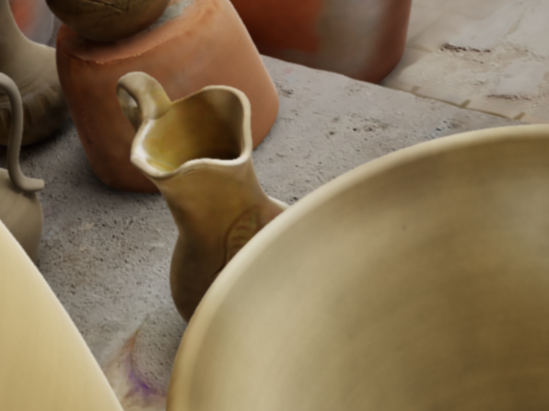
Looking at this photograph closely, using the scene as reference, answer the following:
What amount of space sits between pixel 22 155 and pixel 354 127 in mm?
485

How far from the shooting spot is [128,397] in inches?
46.72

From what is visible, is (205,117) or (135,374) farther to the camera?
(135,374)

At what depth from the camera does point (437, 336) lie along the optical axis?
2.962 feet

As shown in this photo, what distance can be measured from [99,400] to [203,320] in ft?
0.657

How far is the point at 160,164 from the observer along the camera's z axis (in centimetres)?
111.7

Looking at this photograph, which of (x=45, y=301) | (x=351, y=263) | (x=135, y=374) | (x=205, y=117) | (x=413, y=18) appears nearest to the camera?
(x=45, y=301)

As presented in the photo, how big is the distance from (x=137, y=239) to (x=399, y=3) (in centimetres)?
64.1

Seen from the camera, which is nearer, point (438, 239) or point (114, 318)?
point (438, 239)

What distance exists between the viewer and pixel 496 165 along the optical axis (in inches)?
33.04

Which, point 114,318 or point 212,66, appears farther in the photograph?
point 212,66

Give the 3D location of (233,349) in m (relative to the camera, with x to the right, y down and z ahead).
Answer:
(-0.028, 0.100, 0.788)

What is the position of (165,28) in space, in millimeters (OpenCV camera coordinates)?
(-131, -214, 1364)

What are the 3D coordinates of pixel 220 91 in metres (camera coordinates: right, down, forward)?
(-0.053, -0.112, 1.109)

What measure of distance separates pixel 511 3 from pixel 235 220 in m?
1.025

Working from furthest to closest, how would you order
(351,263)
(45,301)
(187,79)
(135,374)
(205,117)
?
(187,79)
(135,374)
(205,117)
(351,263)
(45,301)

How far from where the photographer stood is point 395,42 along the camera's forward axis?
1836 mm

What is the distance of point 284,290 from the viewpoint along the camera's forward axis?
0.826m

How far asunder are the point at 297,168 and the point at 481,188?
0.565m

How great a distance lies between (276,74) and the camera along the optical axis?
156.7 cm

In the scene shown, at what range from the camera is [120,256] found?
1.365 m

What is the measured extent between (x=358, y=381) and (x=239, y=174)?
265 mm

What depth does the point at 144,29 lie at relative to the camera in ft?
4.507
